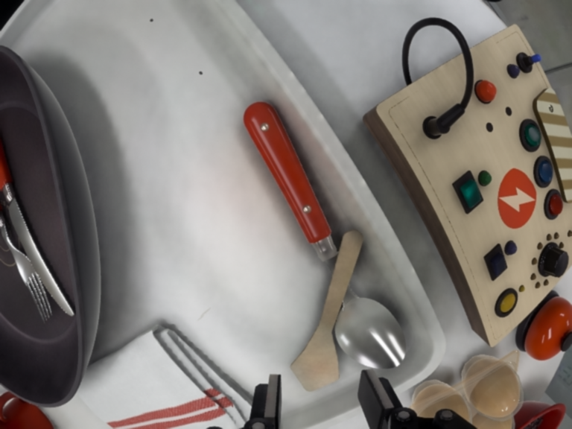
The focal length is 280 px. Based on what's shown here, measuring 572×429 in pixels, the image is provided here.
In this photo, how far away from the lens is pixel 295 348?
178 mm

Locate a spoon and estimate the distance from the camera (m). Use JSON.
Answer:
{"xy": [268, 135], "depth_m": 0.145}

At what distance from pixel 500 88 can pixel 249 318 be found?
0.728 ft

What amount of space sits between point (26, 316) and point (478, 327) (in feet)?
1.324

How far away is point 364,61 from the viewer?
0.153 meters

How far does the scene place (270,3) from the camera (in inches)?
5.79

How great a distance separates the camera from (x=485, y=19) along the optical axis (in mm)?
143

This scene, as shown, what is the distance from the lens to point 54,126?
109 millimetres

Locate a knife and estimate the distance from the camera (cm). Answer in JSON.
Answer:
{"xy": [8, 194], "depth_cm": 15.0}

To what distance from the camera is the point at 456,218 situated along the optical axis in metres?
0.139

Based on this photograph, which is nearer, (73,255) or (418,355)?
(73,255)

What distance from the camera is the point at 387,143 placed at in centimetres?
14.5

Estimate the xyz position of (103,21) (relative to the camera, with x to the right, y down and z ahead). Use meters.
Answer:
(-0.138, -0.146, 0.142)

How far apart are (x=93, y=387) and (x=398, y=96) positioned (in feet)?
1.036

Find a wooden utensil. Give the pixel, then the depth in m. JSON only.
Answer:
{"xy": [314, 372], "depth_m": 0.177}

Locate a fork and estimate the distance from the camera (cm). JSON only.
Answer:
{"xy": [24, 261], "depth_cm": 16.5}

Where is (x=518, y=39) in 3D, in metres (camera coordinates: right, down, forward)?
(0.163, -0.123, 0.119)

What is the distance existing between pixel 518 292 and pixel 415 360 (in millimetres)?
91

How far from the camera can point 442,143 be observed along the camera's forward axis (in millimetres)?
133

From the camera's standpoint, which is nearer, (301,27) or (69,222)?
(69,222)

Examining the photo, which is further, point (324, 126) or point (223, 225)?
point (223, 225)
